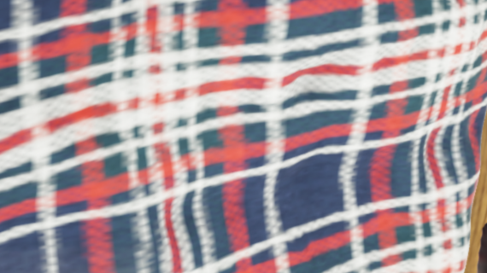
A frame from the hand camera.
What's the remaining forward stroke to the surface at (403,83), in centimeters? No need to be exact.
11 cm

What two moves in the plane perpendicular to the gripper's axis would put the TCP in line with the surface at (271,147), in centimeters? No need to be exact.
1 cm to the right and 2 cm down

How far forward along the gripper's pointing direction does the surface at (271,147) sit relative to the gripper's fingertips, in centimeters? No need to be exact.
9 cm

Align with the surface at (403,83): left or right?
right

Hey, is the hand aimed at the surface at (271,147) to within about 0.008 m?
no

